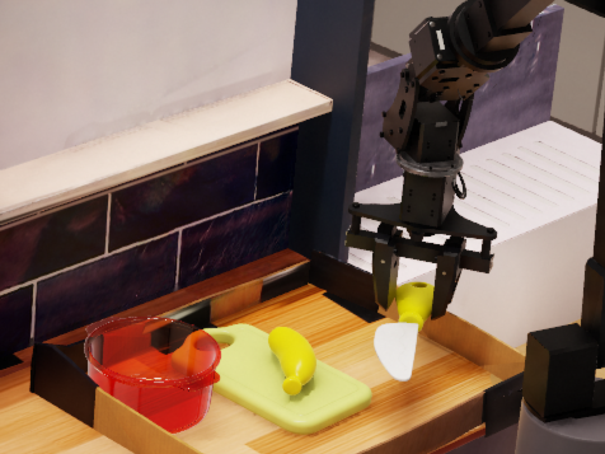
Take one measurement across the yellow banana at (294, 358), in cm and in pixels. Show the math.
Real span ≈ 2.4 cm
Edges: (279, 363), (313, 352)
Apparent span = √((313 - 279)² + (363 - 352)²) = 36 px
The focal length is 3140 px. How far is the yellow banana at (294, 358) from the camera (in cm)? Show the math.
Depth = focal length · real span / apparent span = 3140 · 2.4 / 36 = 209.3 cm
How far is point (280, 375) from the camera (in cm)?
211.2
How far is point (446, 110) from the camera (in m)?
2.09
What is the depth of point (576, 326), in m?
1.91
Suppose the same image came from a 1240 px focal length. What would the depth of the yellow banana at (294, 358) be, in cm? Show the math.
Depth = focal length · real span / apparent span = 1240 · 2.4 / 36 = 82.7 cm
